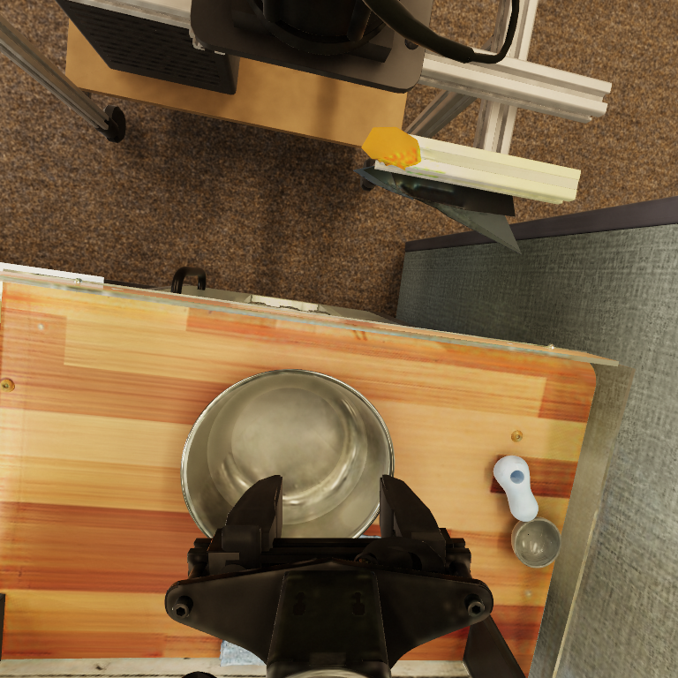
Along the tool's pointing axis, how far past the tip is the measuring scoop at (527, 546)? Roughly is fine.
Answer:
About 12 centimeters
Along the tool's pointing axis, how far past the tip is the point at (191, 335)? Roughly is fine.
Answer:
About 8 centimeters
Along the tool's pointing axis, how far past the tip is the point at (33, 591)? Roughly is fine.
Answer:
About 7 centimeters
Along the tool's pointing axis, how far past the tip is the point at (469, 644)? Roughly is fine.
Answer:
About 11 centimeters
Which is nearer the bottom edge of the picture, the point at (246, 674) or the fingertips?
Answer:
The point at (246, 674)
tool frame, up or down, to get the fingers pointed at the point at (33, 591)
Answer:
Down
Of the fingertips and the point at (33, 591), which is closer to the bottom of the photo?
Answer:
The point at (33, 591)
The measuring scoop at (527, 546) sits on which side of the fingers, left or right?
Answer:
Right
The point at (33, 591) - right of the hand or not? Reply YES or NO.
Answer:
NO
